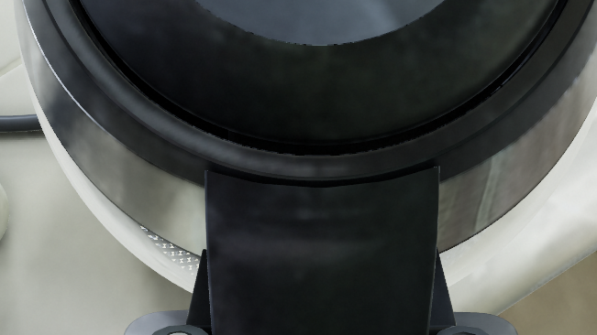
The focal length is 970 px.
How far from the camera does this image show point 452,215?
192 mm

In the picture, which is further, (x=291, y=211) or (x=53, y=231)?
(x=53, y=231)

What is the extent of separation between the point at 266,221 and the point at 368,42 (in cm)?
3.5

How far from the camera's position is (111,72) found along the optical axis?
0.166 meters

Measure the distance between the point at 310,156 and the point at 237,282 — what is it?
0.025 metres

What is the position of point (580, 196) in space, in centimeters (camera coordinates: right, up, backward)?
(12.4, -1.3, -42.4)

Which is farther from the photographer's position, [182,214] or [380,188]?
[182,214]

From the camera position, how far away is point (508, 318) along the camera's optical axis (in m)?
1.335

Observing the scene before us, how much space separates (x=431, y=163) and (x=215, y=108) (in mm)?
38

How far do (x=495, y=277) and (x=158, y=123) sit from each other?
28.1cm

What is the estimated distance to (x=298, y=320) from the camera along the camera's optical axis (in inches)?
6.60

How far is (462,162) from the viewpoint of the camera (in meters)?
0.171

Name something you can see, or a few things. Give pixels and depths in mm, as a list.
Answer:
- black power cord (32, 124): 424 mm

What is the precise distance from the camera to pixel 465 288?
0.418 m

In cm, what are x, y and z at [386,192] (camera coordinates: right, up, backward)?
(1.5, -0.4, -16.4)

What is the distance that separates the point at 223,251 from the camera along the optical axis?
0.547 ft

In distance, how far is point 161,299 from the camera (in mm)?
422

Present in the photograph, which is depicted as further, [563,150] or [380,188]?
[563,150]
